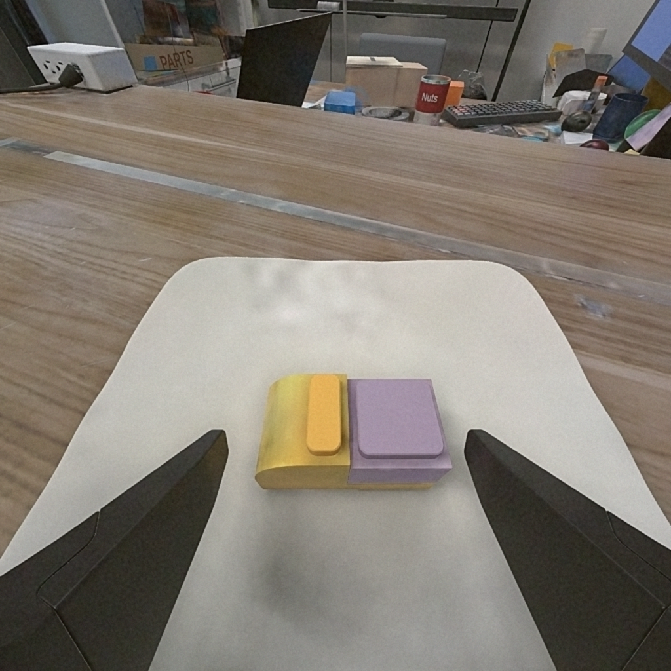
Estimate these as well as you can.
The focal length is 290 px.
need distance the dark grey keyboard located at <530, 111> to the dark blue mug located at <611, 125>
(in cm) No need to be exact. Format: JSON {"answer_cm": 19}
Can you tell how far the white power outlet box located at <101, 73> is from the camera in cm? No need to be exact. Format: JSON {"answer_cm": 46}
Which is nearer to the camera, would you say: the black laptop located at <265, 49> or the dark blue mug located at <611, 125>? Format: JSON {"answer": "black laptop"}
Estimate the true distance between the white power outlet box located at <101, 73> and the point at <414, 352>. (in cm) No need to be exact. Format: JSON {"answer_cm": 66}
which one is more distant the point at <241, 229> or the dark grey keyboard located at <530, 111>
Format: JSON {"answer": "dark grey keyboard located at <530, 111>"}
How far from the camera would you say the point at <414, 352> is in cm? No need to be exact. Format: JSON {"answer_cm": 15}
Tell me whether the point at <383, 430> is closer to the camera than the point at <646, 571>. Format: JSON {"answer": false}
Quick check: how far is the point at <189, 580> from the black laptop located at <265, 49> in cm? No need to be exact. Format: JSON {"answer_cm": 73}
